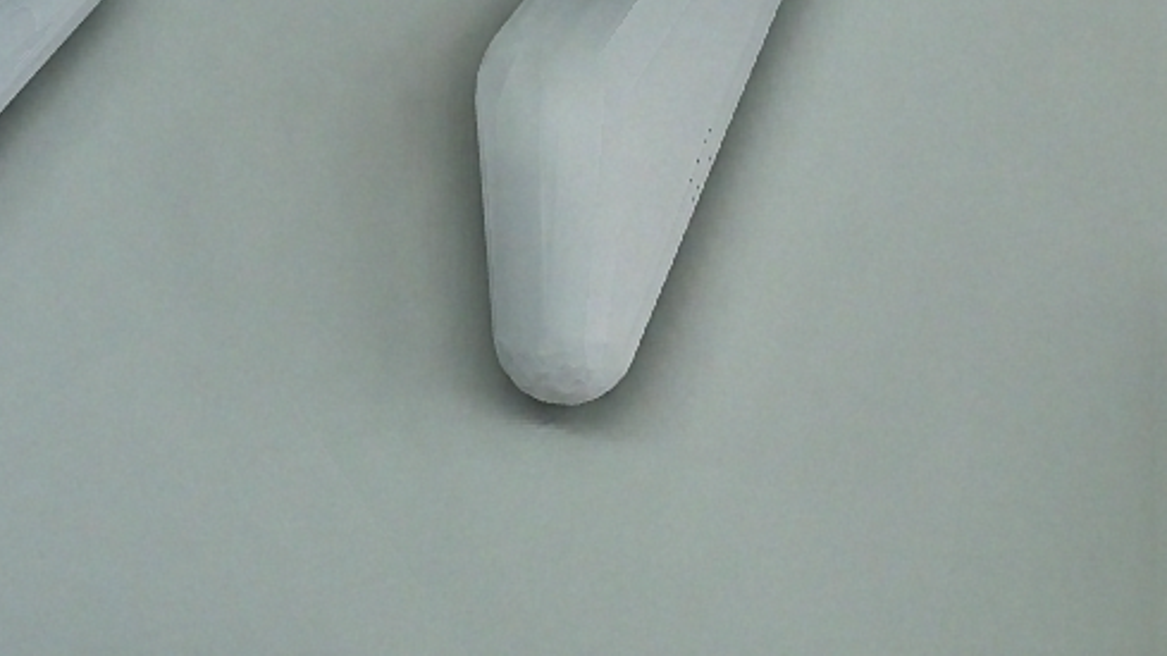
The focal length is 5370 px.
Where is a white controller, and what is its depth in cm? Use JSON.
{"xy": [576, 223], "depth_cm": 101.9}
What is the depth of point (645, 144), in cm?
102.7
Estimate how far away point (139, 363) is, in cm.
104.6
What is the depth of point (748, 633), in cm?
102.3
